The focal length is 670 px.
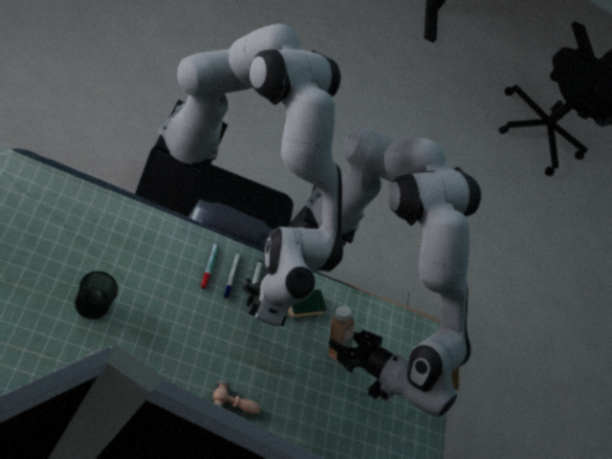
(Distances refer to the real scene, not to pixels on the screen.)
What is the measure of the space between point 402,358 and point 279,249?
0.435 metres

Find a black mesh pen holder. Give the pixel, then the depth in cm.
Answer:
(93,300), 166.7 cm

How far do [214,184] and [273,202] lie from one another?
255 millimetres

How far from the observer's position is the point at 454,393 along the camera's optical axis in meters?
1.589

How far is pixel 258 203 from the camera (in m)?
2.745

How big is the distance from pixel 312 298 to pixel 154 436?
1254 mm

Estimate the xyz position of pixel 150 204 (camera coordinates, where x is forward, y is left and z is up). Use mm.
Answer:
(1874, 434, 71)

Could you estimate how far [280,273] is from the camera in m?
1.494

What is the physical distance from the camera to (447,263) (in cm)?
148.1

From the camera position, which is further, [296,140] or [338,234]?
[338,234]

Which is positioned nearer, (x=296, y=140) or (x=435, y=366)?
(x=296, y=140)

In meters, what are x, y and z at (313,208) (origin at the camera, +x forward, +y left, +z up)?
(2.088, -0.022, 0.064)

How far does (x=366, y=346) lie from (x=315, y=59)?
2.405ft

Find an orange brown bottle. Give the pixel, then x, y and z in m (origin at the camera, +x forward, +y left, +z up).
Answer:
[340, 331], at (1.716, -0.089, -0.261)

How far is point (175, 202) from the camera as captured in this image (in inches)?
84.40

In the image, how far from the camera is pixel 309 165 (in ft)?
4.768

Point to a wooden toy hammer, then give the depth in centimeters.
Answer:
(254, 409), 168.3 centimeters

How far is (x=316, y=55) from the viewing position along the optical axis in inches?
59.11

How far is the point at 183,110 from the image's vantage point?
6.218 feet

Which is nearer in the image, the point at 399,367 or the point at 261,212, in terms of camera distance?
the point at 399,367
